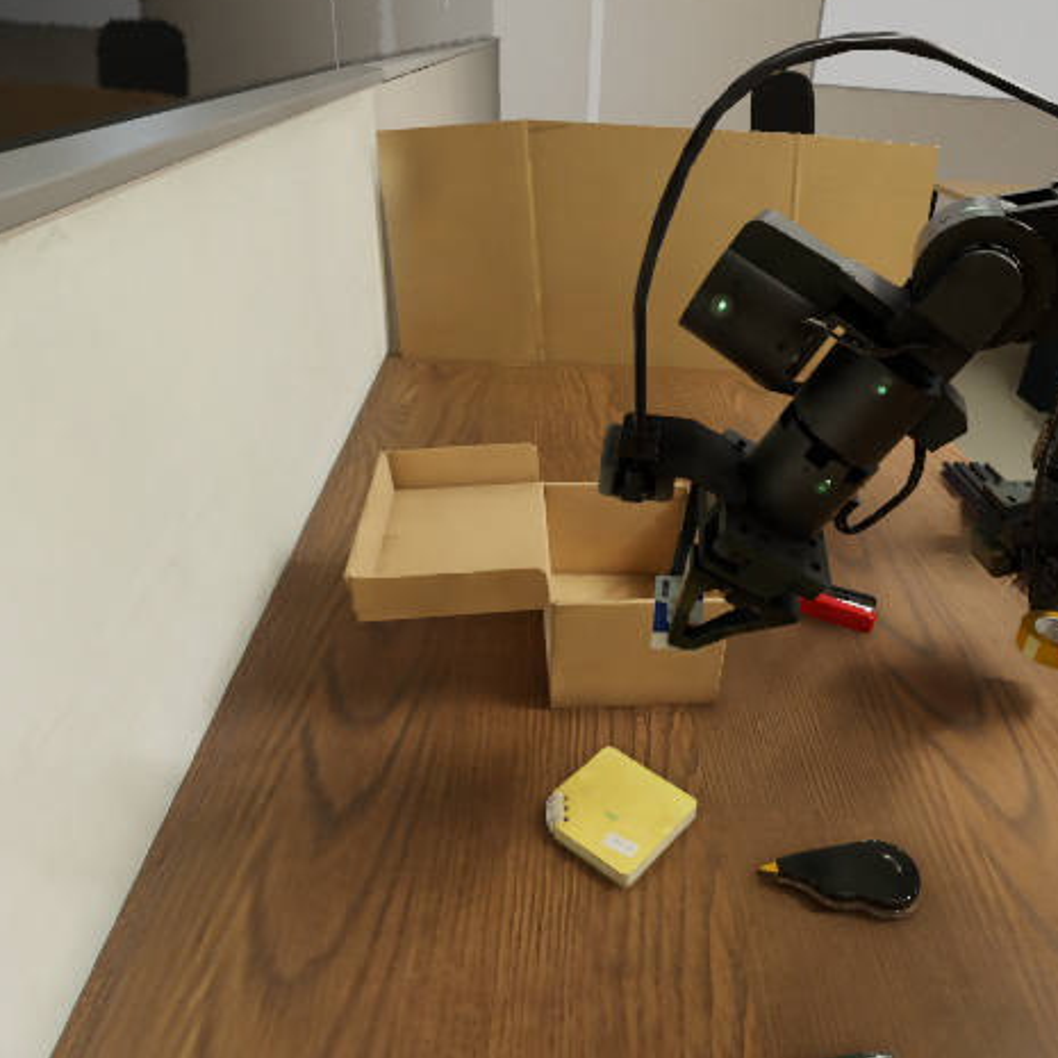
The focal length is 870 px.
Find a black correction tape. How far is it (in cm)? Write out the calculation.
Pixel: (865, 863)
Edge pixels: (777, 857), (921, 886)
Size in pixels = √((921 - 777)² + (886 - 857)²) = 147 px
Physical size ≈ 8.8 cm
Distance = focal length · physical size / size in pixels = 870 · 8.8 / 147 = 52.1 cm
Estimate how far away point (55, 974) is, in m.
0.434
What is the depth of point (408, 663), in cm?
70.9
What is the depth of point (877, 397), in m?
0.407
